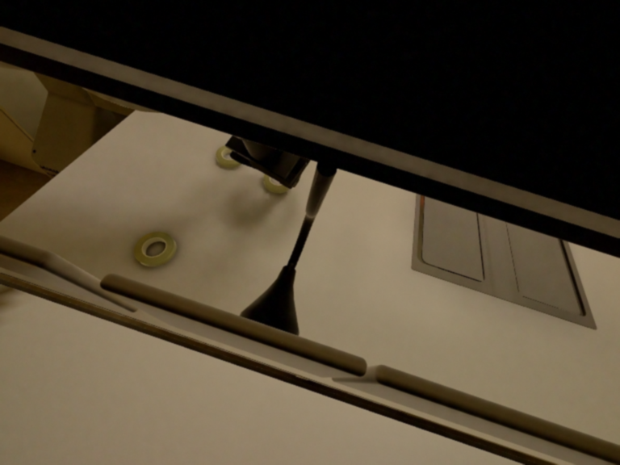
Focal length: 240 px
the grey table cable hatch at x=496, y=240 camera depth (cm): 46.0
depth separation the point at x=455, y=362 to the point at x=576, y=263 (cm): 12.4
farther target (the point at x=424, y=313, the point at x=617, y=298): point at x=617, y=298
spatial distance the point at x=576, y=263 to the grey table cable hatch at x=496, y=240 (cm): 15.9
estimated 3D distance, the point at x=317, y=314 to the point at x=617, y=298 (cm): 54.5
